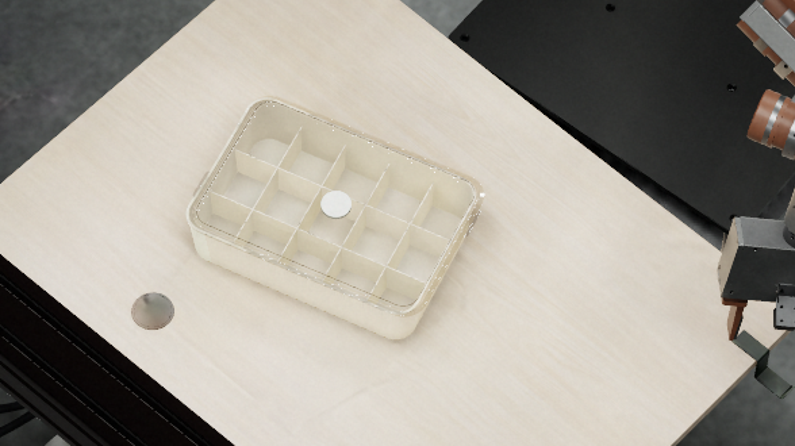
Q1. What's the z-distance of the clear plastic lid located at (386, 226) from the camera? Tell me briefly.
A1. About 4.5 meters.

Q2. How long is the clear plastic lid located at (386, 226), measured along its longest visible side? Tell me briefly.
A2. 0.3 meters.

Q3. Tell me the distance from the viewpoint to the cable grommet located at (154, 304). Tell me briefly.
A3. Looks like 4.5 meters.

